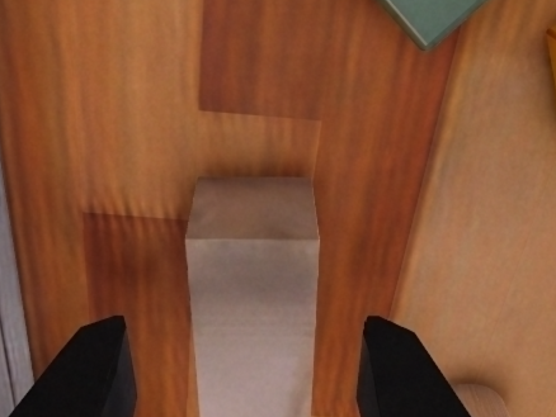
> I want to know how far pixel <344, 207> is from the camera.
Pixel <344, 207> appears at a camera distance of 6.4 inches.
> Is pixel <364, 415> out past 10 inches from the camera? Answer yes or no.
no
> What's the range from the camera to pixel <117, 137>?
Seen from the camera, pixel <117, 137> lies at a depth of 6.0 inches.
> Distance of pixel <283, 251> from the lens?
Pixel <283, 251> lies at roughly 5.3 inches from the camera.
